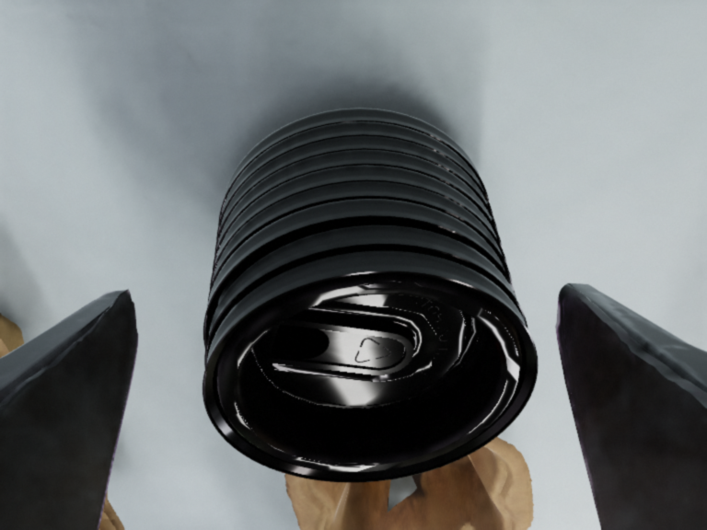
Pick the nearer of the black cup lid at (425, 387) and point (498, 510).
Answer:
black cup lid at (425, 387)
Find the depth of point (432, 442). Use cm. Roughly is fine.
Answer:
23
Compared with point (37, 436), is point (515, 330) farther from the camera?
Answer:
Yes.
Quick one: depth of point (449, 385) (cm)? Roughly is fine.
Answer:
23
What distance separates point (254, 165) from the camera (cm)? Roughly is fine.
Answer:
22
